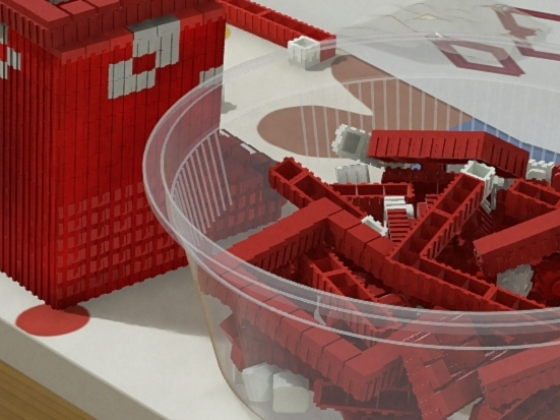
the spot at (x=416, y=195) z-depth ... 69.0 cm.
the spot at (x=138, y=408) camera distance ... 63.9 cm.
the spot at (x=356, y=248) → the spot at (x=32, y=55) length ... 10.5 cm.
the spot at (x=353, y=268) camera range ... 65.2 cm.
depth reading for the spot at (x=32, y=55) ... 64.9 cm.
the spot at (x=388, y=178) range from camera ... 68.5 cm.
